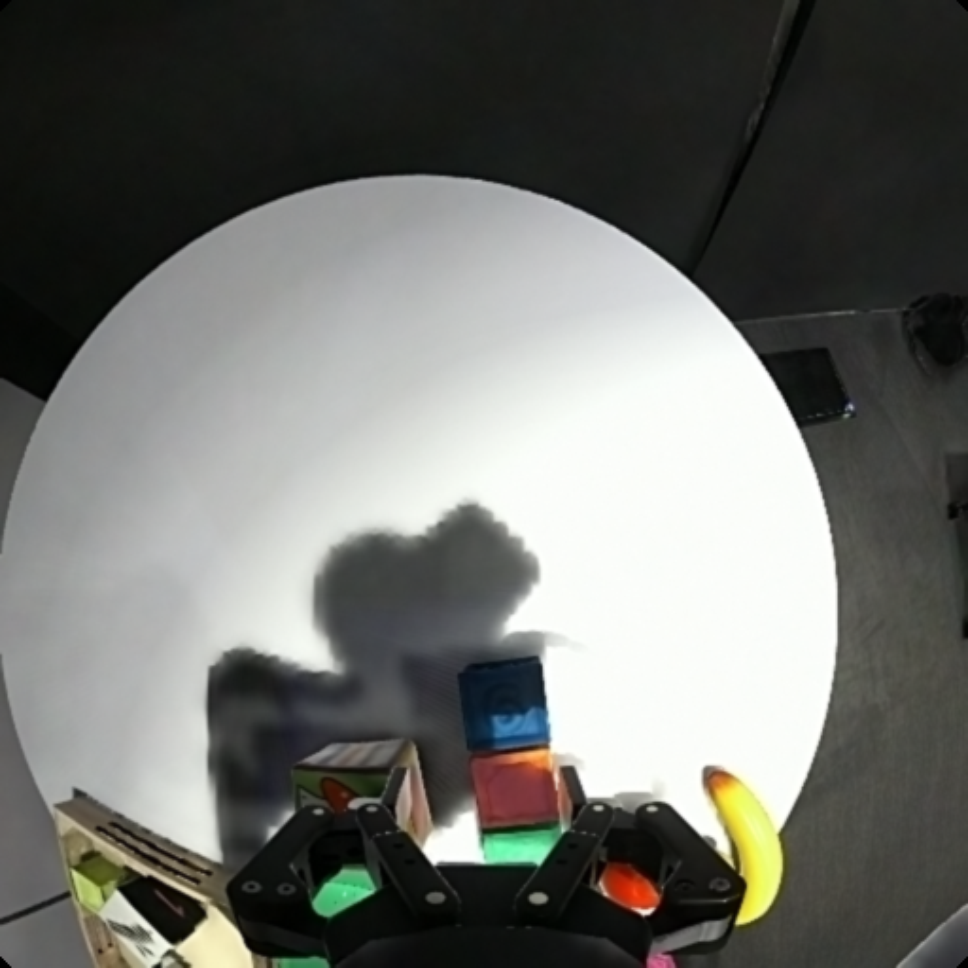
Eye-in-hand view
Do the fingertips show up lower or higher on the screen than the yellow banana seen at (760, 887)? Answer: The fingertips are higher in the photo.
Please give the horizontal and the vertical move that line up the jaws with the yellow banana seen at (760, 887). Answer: Translate 8.5 inches right and 6.9 inches down.
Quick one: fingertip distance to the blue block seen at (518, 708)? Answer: 3.7 inches.
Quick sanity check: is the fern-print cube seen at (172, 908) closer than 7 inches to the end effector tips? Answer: No
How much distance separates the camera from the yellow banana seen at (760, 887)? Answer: The camera is 8.6 inches from the yellow banana seen at (760, 887).
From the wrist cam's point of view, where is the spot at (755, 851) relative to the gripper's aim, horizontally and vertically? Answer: Translate 8.1 inches right and 5.4 inches down.
